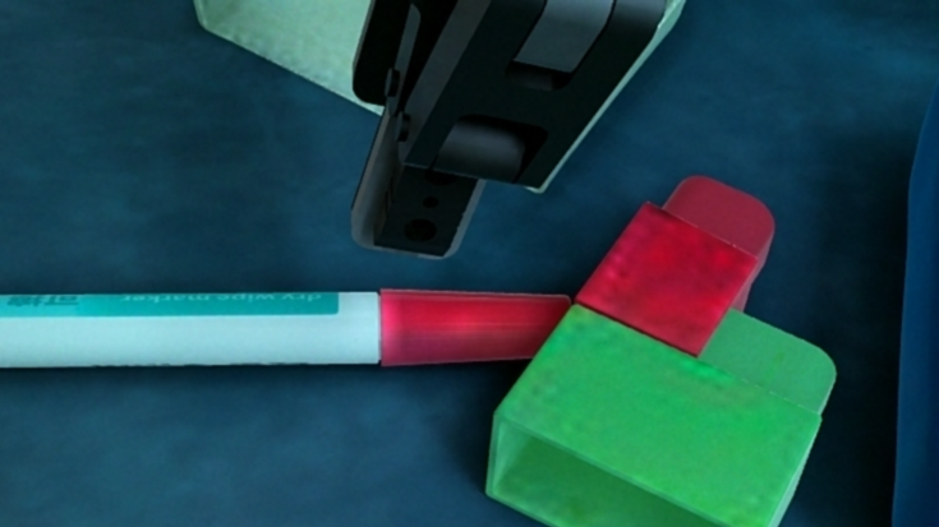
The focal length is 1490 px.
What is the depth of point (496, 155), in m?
0.248
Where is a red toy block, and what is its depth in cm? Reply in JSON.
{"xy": [640, 289], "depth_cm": 34.4}
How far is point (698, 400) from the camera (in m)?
0.324
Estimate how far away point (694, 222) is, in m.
0.363
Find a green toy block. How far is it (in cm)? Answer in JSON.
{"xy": [686, 456], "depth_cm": 31.4}
